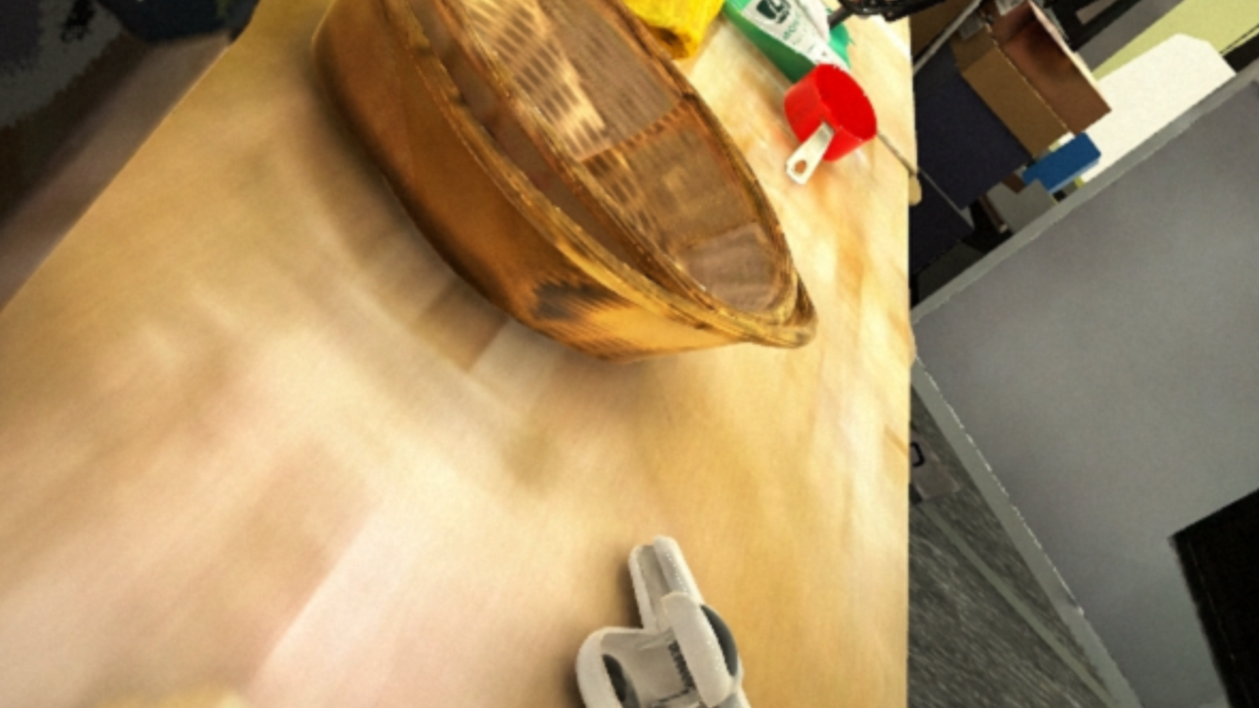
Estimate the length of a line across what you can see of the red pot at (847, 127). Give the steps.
Real size ≈ 6.8 cm
Opposite edges: (795, 85), (842, 158)
Apparent size = √((842 − 795)² + (158 − 85)²) = 87 px
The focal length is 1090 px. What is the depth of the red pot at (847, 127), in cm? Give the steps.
Depth = focal length × real size ÷ apparent size = 1090 × 6.8 ÷ 87 = 85.2 cm
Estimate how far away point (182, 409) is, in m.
0.28
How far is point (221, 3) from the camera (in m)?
0.18
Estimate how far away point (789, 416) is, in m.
0.54
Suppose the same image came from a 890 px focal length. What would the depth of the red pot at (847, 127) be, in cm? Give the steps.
Depth = focal length × real size ÷ apparent size = 890 × 6.8 ÷ 87 = 69.6 cm
